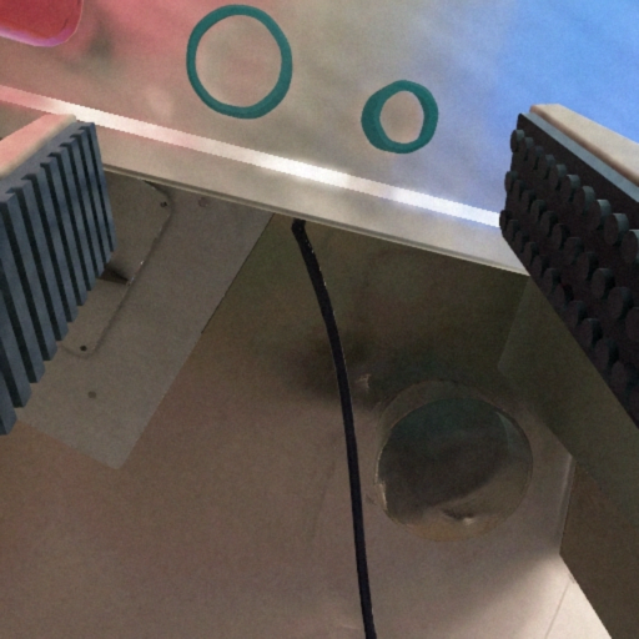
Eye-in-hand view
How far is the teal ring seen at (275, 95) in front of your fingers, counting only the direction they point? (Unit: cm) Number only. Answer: 12.4
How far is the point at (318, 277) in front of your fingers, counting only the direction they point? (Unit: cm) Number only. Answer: 19.6
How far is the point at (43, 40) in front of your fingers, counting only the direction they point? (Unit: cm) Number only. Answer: 12.8
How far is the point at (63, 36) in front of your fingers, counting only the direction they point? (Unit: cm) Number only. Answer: 13.5
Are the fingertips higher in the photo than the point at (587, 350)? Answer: yes
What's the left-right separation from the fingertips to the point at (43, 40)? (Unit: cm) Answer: left: 8.3
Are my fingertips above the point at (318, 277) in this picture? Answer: yes
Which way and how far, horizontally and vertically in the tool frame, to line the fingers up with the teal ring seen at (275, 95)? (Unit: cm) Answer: left: 0.9; down: 1.4
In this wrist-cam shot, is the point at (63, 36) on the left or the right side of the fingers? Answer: left
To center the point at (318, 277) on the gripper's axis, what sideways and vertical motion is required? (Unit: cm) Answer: right: 0.8; down: 11.9
